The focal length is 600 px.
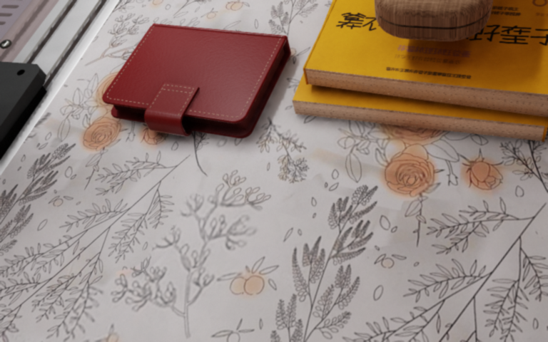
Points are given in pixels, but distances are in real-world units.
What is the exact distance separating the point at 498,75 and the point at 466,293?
11.9 centimetres

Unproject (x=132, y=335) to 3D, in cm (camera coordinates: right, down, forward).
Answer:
(-7.2, 8.4, 30.5)

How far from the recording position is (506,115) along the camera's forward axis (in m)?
0.325

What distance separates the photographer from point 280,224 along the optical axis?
328 millimetres

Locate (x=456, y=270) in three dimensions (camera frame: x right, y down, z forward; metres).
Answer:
(0.088, 0.048, 0.291)

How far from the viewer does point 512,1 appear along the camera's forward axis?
13.95 inches

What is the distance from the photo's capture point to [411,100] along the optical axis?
0.346 metres

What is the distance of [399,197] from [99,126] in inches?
8.14

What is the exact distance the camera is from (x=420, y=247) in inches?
11.89

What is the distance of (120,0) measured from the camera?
0.500m

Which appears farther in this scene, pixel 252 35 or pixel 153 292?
pixel 252 35

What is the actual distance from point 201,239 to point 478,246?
0.145 metres

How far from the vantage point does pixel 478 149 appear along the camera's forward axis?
0.331 meters

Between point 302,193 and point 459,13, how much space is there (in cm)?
12.4

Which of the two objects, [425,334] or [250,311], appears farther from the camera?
[250,311]

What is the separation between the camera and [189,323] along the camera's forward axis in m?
0.302

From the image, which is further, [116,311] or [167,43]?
[167,43]

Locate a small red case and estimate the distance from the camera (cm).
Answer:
[205, 97], 37.7 cm
